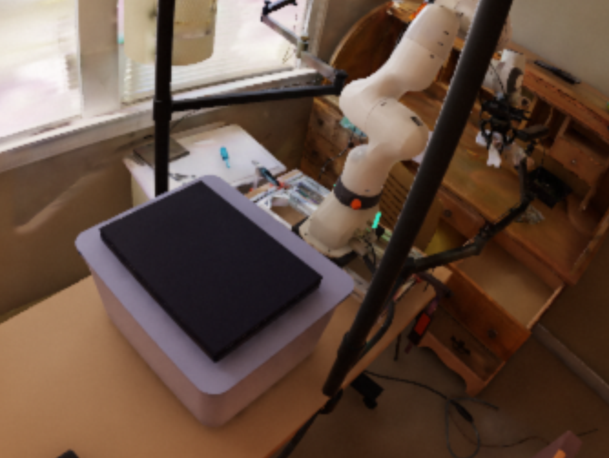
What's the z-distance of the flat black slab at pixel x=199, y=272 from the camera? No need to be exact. 33 inches
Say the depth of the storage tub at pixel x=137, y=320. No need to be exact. 30 inches
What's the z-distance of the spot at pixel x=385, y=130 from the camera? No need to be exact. 40 inches
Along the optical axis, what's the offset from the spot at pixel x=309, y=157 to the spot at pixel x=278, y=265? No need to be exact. -50 inches
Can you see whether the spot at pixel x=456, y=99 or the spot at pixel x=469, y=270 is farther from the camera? The spot at pixel x=469, y=270
